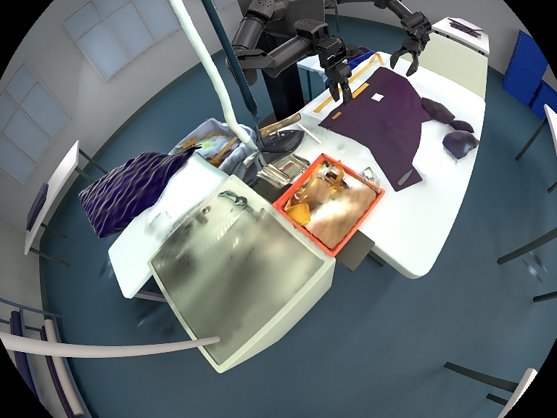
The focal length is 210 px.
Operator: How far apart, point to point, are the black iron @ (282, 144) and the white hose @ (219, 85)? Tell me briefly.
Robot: approx 32.6 cm
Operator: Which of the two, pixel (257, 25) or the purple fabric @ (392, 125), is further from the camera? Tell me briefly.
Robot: Farther: the purple fabric @ (392, 125)
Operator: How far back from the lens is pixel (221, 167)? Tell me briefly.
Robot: Pixel (221, 167) sits about 94.8 cm away.
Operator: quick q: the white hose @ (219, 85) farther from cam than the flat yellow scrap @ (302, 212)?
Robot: No
